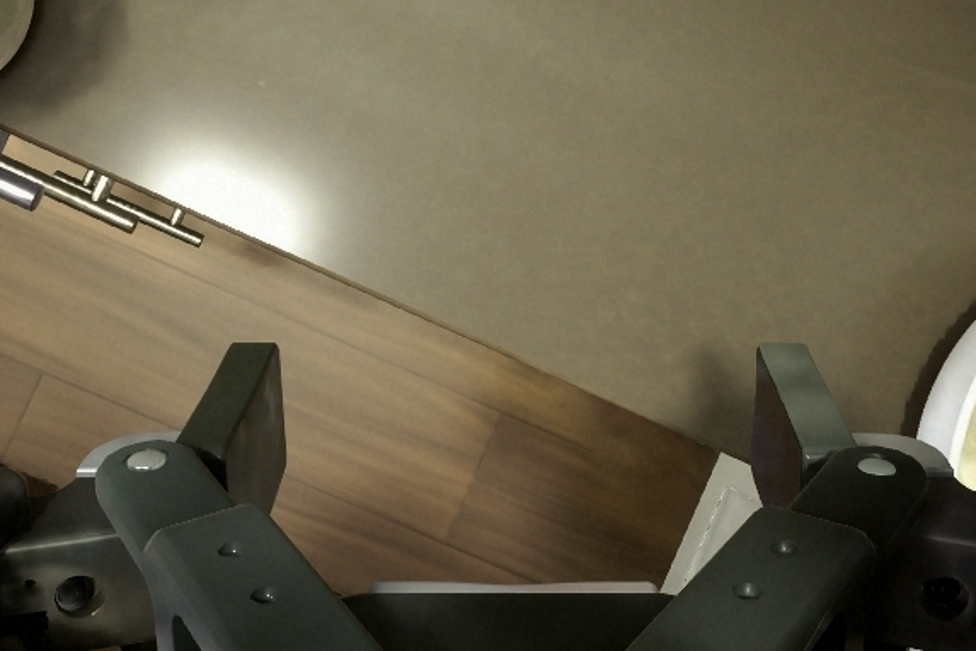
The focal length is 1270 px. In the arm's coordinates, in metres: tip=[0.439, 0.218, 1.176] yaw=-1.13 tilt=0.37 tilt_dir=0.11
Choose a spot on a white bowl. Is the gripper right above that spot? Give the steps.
White bowl: pixel (956, 414)
Where the gripper would land: (390, 297)
Gap right in the image ≈ 0.148 m
Gap up in the image ≈ -0.023 m
Image right, in the arm's axes = (cos(yaw), sin(yaw)) = (cos(-1.13), sin(-1.13)) = (0.427, -0.904)
Image up, in the arm's axes = (-sin(yaw), cos(yaw)) = (0.904, 0.427)
Move = gap right × image right + gap up × image up = 0.148 × (0.427, -0.904) + (-0.023) × (0.904, 0.427) = (0.042, -0.144) m
New position = tip + move = (0.439, 0.218) + (0.042, -0.144) = (0.481, 0.074) m
Length of the move = √(0.042² + (-0.144)²) = 0.150 m
Lined up (within 0.02 m)? 0.150 ≥ 0.02, so no
